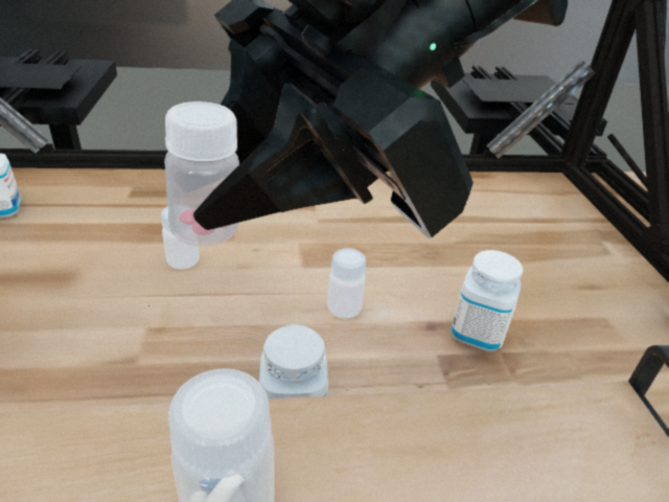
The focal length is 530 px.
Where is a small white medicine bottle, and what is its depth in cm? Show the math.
Position in the image: (342, 301)
Opposite edges: (328, 294), (362, 297)
Size in pixels = √((362 - 328)² + (297 - 294)²) = 34 px
Actual size ≈ 3.2 cm
Distance from the camera = focal length · actual size / size in pixels = 530 · 3.2 / 34 = 49.9 cm
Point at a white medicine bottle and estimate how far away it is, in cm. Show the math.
Position in the image: (481, 322)
Opposite edges: (457, 302), (511, 317)
Size in pixels = √((511 - 457)² + (317 - 302)²) = 56 px
Actual size ≈ 4.7 cm
Distance from the camera = focal length · actual size / size in pixels = 530 · 4.7 / 56 = 44.5 cm
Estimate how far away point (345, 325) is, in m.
0.500
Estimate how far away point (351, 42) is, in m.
0.219
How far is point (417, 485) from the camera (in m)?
0.214
